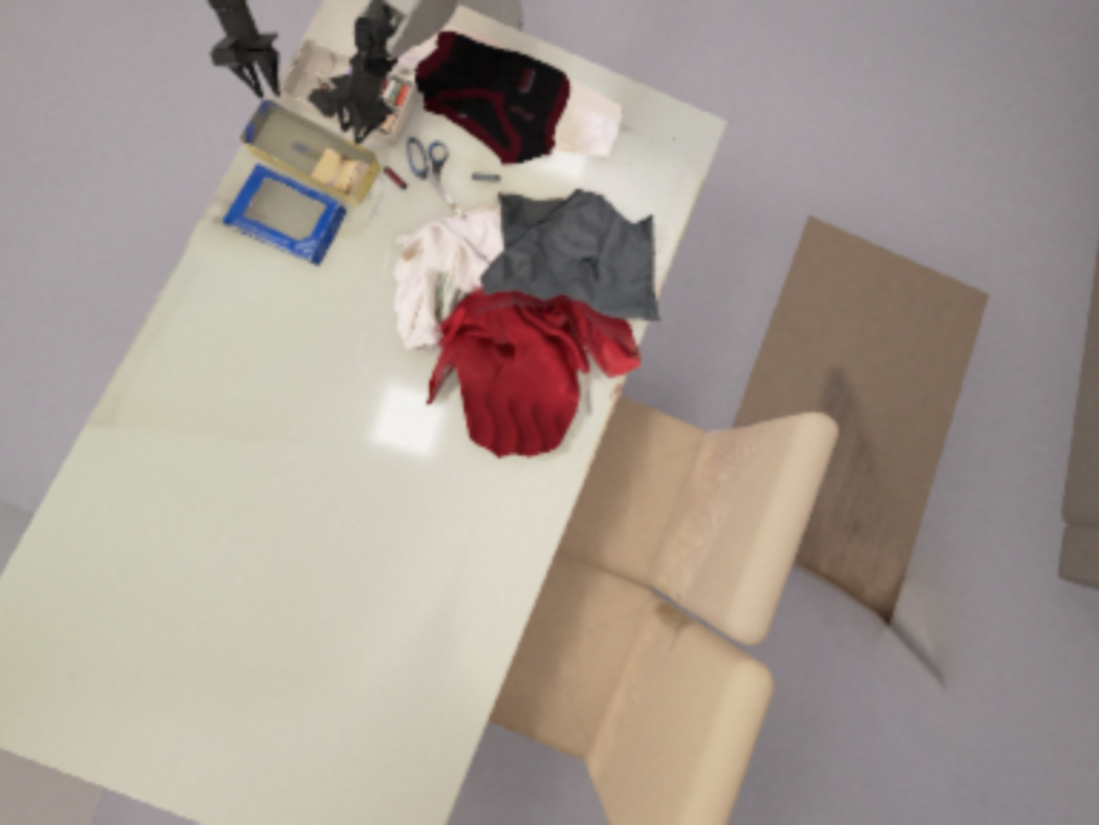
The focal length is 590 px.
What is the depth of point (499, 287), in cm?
116.9
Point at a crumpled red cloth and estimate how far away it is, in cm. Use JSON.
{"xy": [516, 408], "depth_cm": 116.5}
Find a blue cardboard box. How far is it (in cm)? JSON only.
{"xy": [264, 201], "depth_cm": 119.2}
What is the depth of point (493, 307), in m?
1.179
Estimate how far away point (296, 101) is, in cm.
123.8
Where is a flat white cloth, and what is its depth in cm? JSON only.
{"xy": [596, 113], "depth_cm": 132.3}
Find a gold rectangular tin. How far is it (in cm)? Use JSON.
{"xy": [296, 144], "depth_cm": 124.8}
